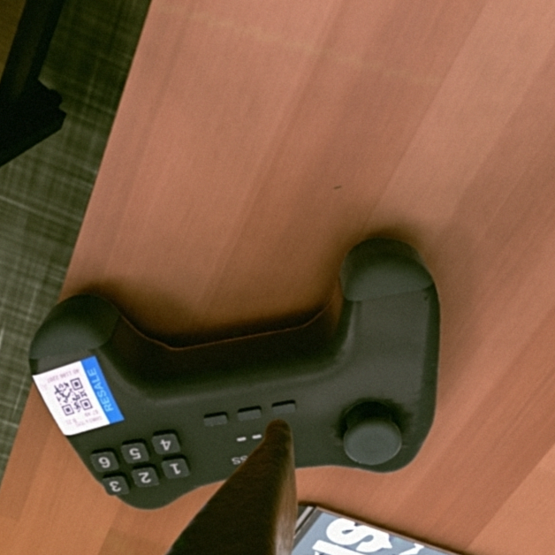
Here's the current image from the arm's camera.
depth of the gamepad at (342, 380): 21.0 cm
depth of the spot at pixel (452, 512): 29.2 cm
depth of the spot at pixel (181, 104): 20.8 cm
depth of the spot at pixel (378, 197): 22.0 cm
depth of the spot at pixel (34, 1): 51.5 cm
